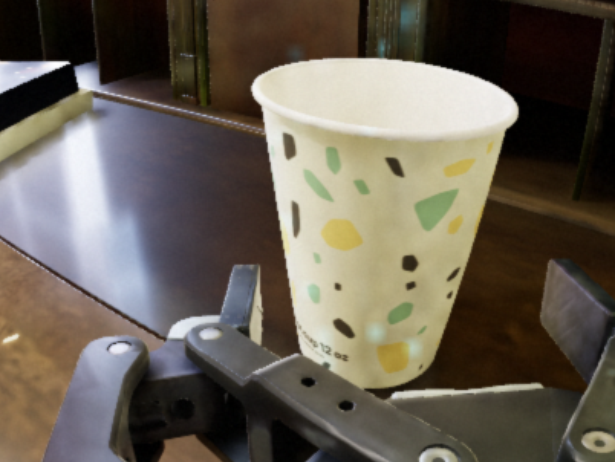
### Now determine: the cream book seen at (83, 101) or the white patterned coffee cup seen at (401, 196), which is farther from the camera?
a. the white patterned coffee cup
b. the cream book
b. the cream book

### Find the true width of the white patterned coffee cup seen at (401, 196).
a. 36 mm
b. 70 mm
b. 70 mm

### How long is it, the white patterned coffee cup seen at (401, 196)?
a. 122 mm
b. 84 mm
a. 122 mm

